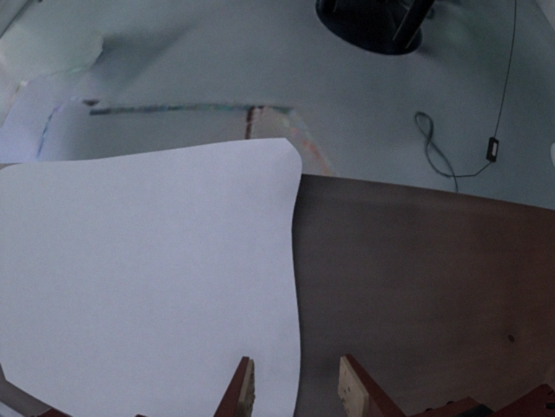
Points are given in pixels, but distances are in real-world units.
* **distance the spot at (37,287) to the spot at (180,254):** 139 millimetres.
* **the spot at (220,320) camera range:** 137 millimetres.
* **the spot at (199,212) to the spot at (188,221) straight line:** 8 millimetres.
